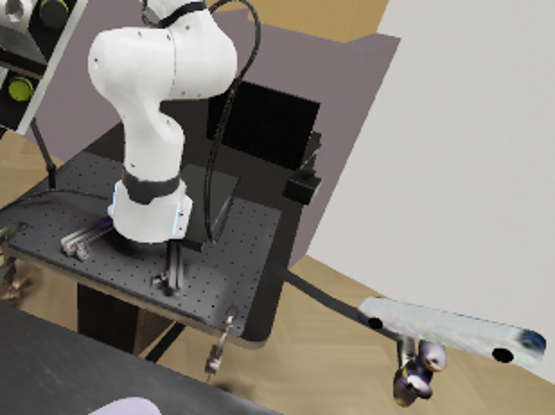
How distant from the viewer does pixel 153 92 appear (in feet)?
2.171

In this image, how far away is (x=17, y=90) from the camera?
11.20 inches

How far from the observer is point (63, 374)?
60.7cm

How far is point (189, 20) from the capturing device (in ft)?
2.191

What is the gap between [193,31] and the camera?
67.2 cm

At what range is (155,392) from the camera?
0.650 meters

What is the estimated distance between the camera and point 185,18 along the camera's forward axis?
2.188 ft

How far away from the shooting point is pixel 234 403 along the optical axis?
694mm
